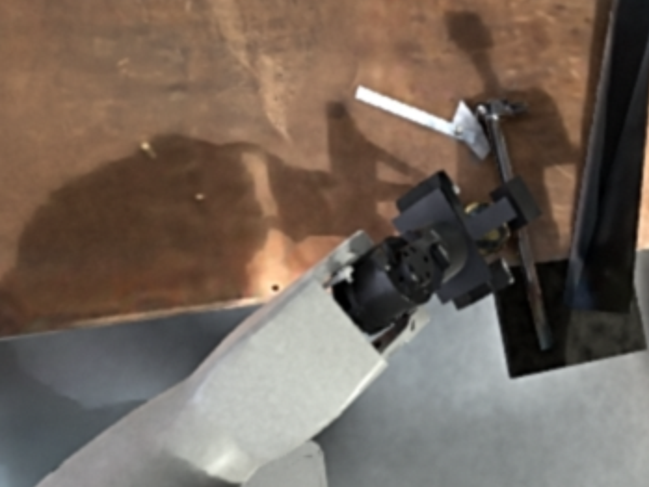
**Work out how far the bent metal channel near (601,246) is from the camera's viewpoint. Report lengths in centimeters.**
Roughly 66.4 centimetres

**Work out how far the metal angle gauge near (462,129) is from the camera's viewpoint. Report lengths in centimeters.**
Roughly 66.8 centimetres

**Work out how far the spot at pixel (222,289) is from the camera's viewpoint. Report lengths in centimeters.**
Roughly 59.8 centimetres

**Work out how far the spot at pixel (298,484) is from the camera's viewpoint. Report lengths in centimeters.**
Roughly 120.6 centimetres

